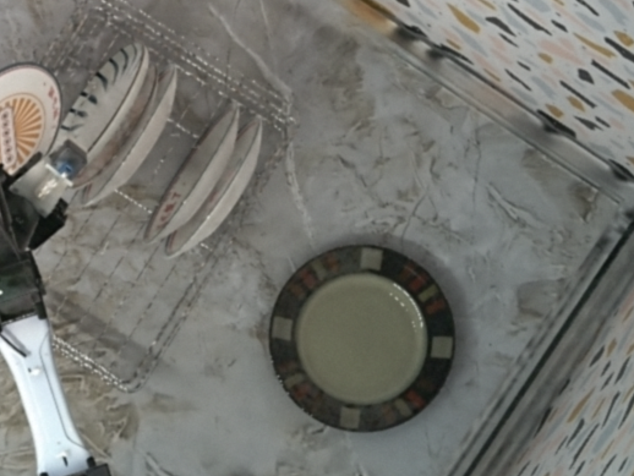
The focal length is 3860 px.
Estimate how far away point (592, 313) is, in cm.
474.2
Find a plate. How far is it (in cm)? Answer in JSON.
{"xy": [366, 343], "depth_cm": 467.1}
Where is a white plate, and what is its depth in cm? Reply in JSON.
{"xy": [184, 193], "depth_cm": 465.3}
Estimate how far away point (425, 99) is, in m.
4.719
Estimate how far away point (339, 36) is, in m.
4.728
